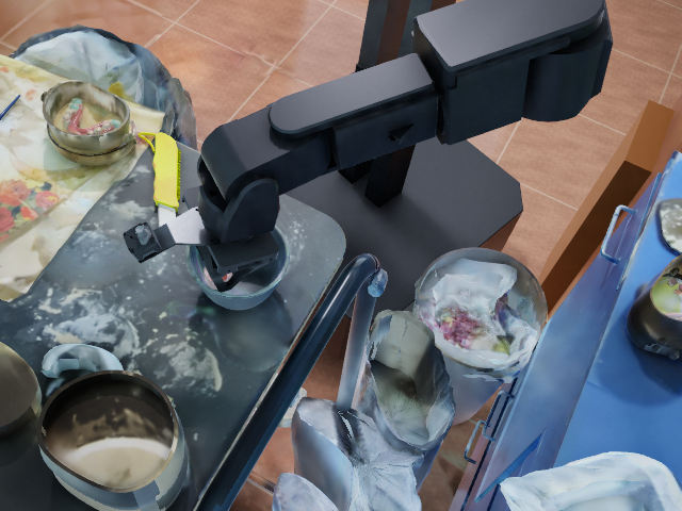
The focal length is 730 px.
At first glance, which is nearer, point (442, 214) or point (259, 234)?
point (259, 234)

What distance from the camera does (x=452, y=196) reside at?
180.1cm

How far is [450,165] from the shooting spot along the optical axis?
1.856m

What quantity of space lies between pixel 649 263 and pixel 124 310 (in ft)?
2.134

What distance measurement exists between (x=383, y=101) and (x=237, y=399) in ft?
1.131

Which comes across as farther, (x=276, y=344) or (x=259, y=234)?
(x=276, y=344)

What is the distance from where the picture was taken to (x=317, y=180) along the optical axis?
5.842 ft

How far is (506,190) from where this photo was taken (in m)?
1.832

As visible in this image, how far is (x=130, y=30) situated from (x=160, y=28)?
0.310 feet

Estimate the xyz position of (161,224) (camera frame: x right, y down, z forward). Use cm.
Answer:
(-21.3, -3.7, 86.8)

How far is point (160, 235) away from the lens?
27.59 inches

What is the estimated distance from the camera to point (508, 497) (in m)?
0.693

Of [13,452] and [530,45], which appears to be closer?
[530,45]

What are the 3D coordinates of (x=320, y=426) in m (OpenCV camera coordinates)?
(-0.035, 0.288, 1.232)

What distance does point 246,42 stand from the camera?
94.08 inches

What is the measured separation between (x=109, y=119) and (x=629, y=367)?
27.49 inches

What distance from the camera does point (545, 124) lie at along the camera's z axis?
2339 mm
